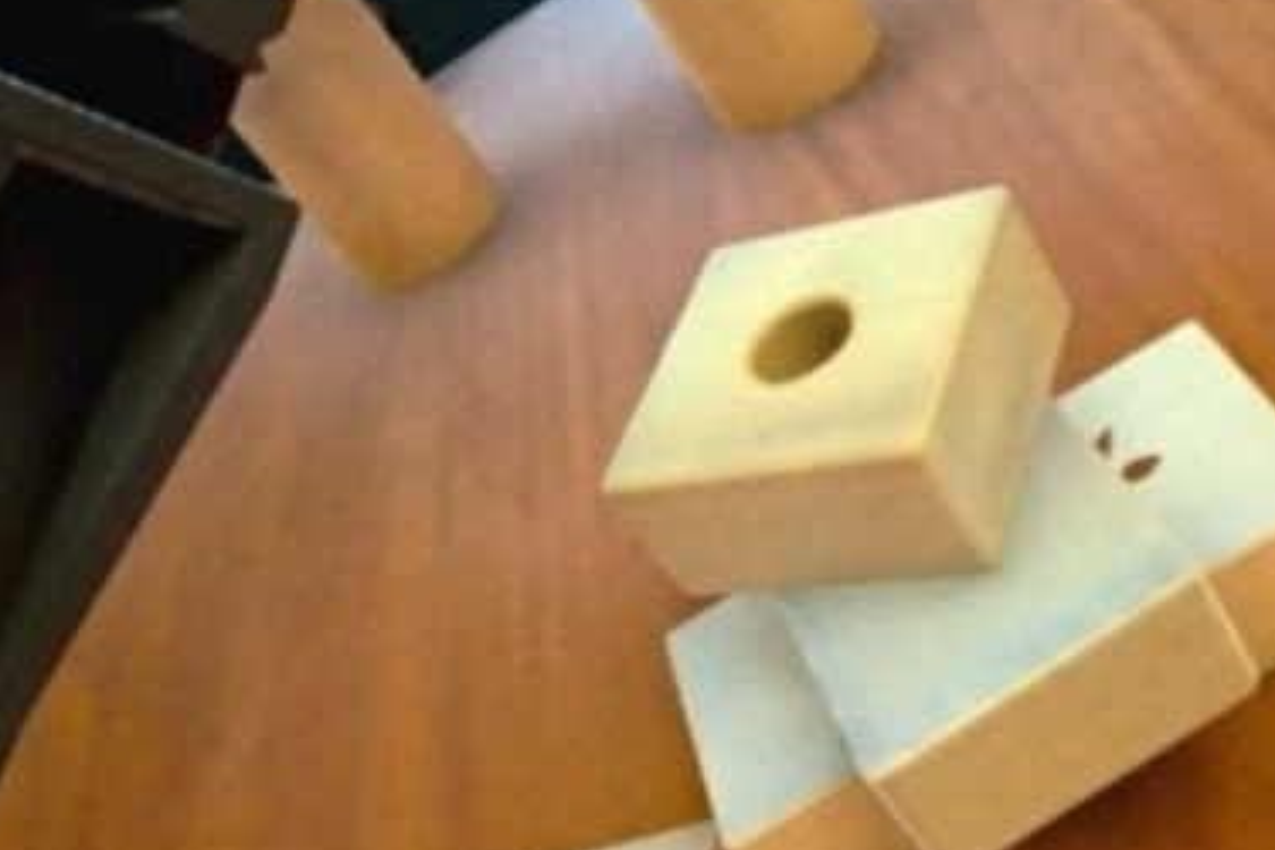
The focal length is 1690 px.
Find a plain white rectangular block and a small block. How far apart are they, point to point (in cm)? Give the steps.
Plain white rectangular block: at (1082, 586), depth ≈ 12.5 cm
Small block: at (770, 436), depth ≈ 13.2 cm
Offset in the image plane ≈ 2.5 cm
Depth offset = 13.2 - 12.5 = 0.7 cm
Straight-line distance = √(offset in the image plane² + depth offset²) = √(2.5² + 0.7²) = 2.6 cm
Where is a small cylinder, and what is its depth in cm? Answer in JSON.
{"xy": [759, 52], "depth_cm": 25.6}
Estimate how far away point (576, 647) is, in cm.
20.1
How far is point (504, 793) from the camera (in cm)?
19.0
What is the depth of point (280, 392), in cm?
29.5
